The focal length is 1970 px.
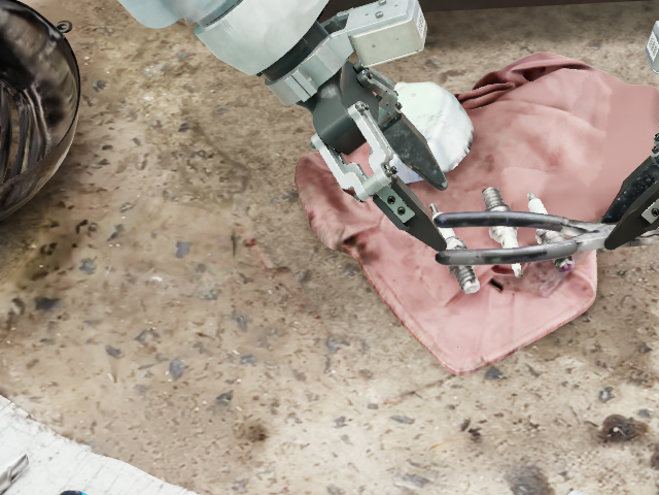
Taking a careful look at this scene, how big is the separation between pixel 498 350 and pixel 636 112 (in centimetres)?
24.9

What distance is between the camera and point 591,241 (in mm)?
1323

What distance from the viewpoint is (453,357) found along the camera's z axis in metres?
1.400

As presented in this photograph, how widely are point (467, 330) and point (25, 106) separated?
1.377ft

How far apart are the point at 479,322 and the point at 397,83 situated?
0.230 meters

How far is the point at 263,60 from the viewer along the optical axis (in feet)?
4.080

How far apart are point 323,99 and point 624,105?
370mm

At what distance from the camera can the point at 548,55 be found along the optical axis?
62.48 inches

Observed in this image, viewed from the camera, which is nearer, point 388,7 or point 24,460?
point 388,7

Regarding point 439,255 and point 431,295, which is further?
point 431,295

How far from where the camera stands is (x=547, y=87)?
155.0 centimetres

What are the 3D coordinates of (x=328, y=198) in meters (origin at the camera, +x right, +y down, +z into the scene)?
(0.000, -0.037, 1.497)

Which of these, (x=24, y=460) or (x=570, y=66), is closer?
(x=24, y=460)

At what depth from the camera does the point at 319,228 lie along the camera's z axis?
148.7 centimetres

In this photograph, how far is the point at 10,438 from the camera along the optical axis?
4.471ft

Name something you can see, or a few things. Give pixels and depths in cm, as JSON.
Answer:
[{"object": "black handled pliers", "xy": [581, 235], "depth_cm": 132.8}]

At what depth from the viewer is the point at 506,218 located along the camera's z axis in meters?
1.360

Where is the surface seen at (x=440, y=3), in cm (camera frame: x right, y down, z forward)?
(8.9, -19.6, 159.0)
